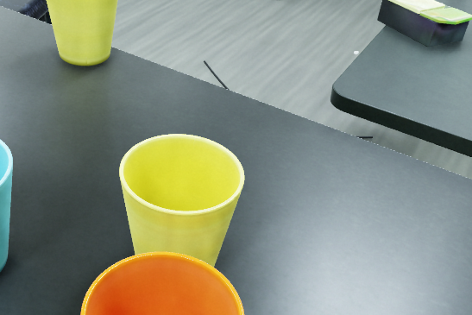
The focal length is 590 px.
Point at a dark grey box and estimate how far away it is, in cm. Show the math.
Pixel: (454, 34)
Edge pixels: (378, 12), (463, 38)
Apparent size = sqrt((463 - 378)^2 + (38 - 12)^2) = 89 px
Real size ≈ 10.3 cm
Distance = focal length * real size / apparent size = 590 * 10.3 / 89 = 68.3 cm
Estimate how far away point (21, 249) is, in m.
0.414
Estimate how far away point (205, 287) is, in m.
0.312
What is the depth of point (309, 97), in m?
2.018
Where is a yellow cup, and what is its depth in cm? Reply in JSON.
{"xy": [189, 173], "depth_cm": 41.1}
